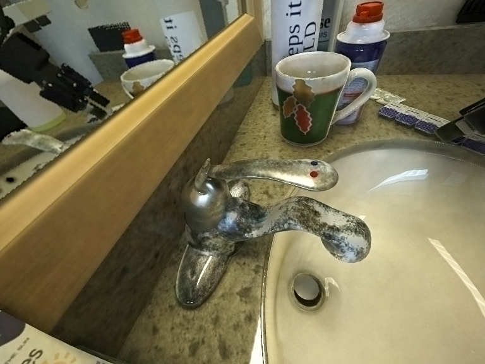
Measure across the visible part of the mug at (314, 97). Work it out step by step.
True size ≈ 12.4 cm
Edge pixels: (278, 101), (373, 93)
Size in pixels = √((373 - 278)² + (101 - 93)²) = 95 px
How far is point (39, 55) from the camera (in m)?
0.10
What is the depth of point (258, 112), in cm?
39.3
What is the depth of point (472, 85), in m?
0.35
